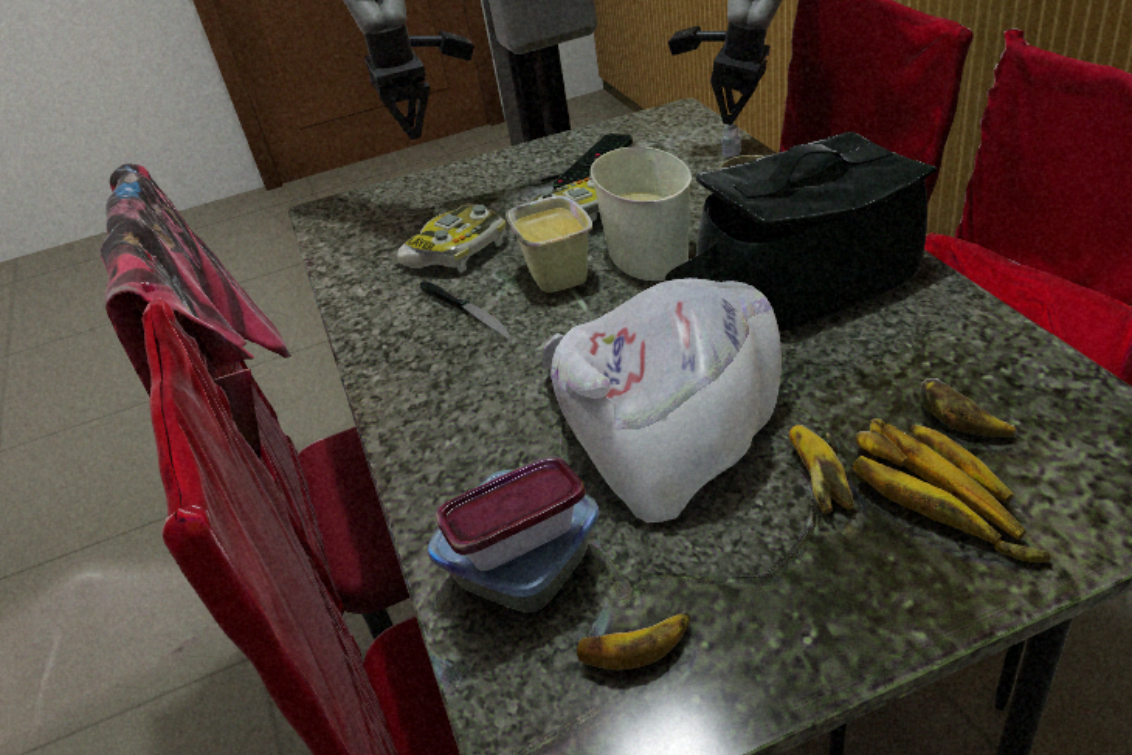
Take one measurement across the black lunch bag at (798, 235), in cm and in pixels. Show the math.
Physical size ≈ 31.4 cm
Edges: (666, 273), (927, 199)
Apparent size = sqrt((927 - 666)^2 + (273 - 199)^2) = 271 px
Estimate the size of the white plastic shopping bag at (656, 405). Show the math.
Physical size ≈ 22.6 cm
Edges: (581, 443), (779, 344)
Apparent size = sqrt((779 - 581)^2 + (443 - 344)^2) = 221 px
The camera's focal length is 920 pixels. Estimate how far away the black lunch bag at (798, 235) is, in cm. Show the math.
Depth = focal length * physical size / apparent size = 920 * 31.4 / 271 = 106.6 cm
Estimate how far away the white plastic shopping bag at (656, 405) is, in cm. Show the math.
Depth = focal length * physical size / apparent size = 920 * 22.6 / 221 = 94.1 cm
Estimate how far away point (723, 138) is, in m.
1.44
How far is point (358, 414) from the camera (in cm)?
104.1
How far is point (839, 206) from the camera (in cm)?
104.1
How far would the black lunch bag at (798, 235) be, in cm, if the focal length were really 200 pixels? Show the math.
Depth = focal length * physical size / apparent size = 200 * 31.4 / 271 = 23.2 cm
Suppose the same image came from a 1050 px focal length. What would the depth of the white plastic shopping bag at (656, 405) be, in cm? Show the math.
Depth = focal length * physical size / apparent size = 1050 * 22.6 / 221 = 107.4 cm
